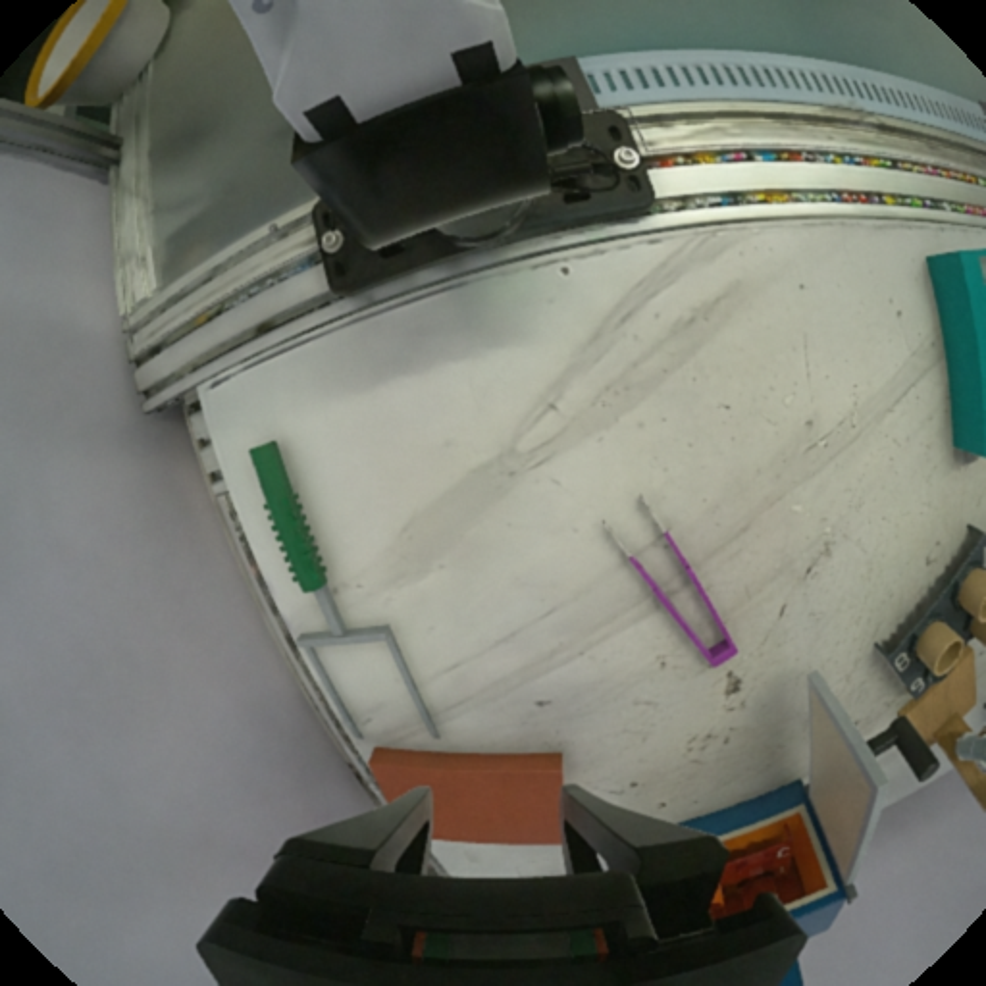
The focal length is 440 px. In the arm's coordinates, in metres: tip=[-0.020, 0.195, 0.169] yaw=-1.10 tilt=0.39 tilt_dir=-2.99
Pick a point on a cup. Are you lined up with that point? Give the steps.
Cup: pixel (946, 644)
Where the gripper would land: (528, 585)
Error right in the picture ≈ 0.336 m
Error up in the picture ≈ -0.027 m
Picture right, in the arm's axes = (cos(yaw), sin(yaw)) = (cos(-1.10), sin(-1.10)) = (0.454, -0.891)
Picture up, in the arm's axes = (-sin(yaw), cos(yaw)) = (0.891, 0.454)
Move = error right × picture right + error up × picture up = 0.336 × (0.454, -0.891) + (-0.027) × (0.891, 0.454) = (0.128, -0.312) m
Goal = tip + move = (-0.020, 0.195) + (0.128, -0.312) = (0.108, -0.117) m
Distance to move = √(0.128² + (-0.312)²) = 0.337 m
Lined up (within 0.02 m)? 0.337 ≥ 0.02, so no
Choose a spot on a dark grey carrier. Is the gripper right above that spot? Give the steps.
Dark grey carrier: pixel (938, 609)
Where the gripper would land: (528, 585)
Error right in the picture ≈ 0.352 m
Error up in the picture ≈ -0.016 m
Picture right, in the arm's axes = (cos(yaw), sin(yaw)) = (cos(-1.10), sin(-1.10)) = (0.454, -0.891)
Picture up, in the arm's axes = (-sin(yaw), cos(yaw)) = (0.891, 0.454)
Move = error right × picture right + error up × picture up = 0.352 × (0.454, -0.891) + (-0.016) × (0.891, 0.454) = (0.146, -0.321) m
Goal = tip + move = (-0.020, 0.195) + (0.146, -0.321) = (0.126, -0.126) m
Distance to move = √(0.146² + (-0.321)²) = 0.353 m
Lined up (within 0.02 m)? 0.353 ≥ 0.02, so no
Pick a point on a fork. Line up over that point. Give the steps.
Fork: pixel (278, 499)
Where the gripper would land: (528, 585)
Error right in the picture ≈ -0.166 m
Error up in the picture ≈ 0.058 m
Picture right, in the arm's axes = (cos(yaw), sin(yaw)) = (cos(-1.10), sin(-1.10)) = (0.454, -0.891)
Picture up, in the arm's axes = (-sin(yaw), cos(yaw)) = (0.891, 0.454)
Move = error right × picture right + error up × picture up = -0.166 × (0.454, -0.891) + 0.058 × (0.891, 0.454) = (-0.024, 0.174) m
Goal = tip + move = (-0.020, 0.195) + (-0.024, 0.174) = (-0.044, 0.369) m
Distance to move = √((-0.024)² + 0.174²) = 0.176 m
Lined up to begin with (within 0.02 m)? 0.176 ≥ 0.02, so no
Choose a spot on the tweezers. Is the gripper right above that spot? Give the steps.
Tweezers: pixel (719, 653)
Where the gripper would land: (528, 585)
Error right in the picture ≈ 0.139 m
Error up in the picture ≈ -0.046 m
Picture right, in the arm's axes = (cos(yaw), sin(yaw)) = (cos(-1.10), sin(-1.10)) = (0.454, -0.891)
Picture up, in the arm's axes = (-sin(yaw), cos(yaw)) = (0.891, 0.454)
Move = error right × picture right + error up × picture up = 0.139 × (0.454, -0.891) + (-0.046) × (0.891, 0.454) = (0.022, -0.145) m
Goal = tip + move = (-0.020, 0.195) + (0.022, -0.145) = (0.002, 0.050) m
Distance to move = √(0.022² + (-0.145)²) = 0.147 m
Lined up (within 0.02 m)? 0.147 ≥ 0.02, so no
